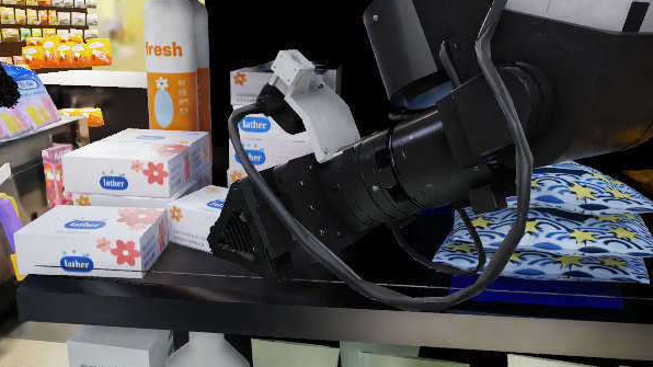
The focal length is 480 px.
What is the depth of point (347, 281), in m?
0.18
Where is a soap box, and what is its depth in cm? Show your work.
Pixel: (153, 164)
Opposite edges: (62, 166), (192, 172)
Size in the image = √((192 − 62)² + (172 − 166)²) = 130 px
Actual size ≈ 11.5 cm
Depth = focal length × actual size / size in the image = 480 × 11.5 / 130 = 42.5 cm
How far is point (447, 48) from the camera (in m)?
0.25
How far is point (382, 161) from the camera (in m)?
0.29
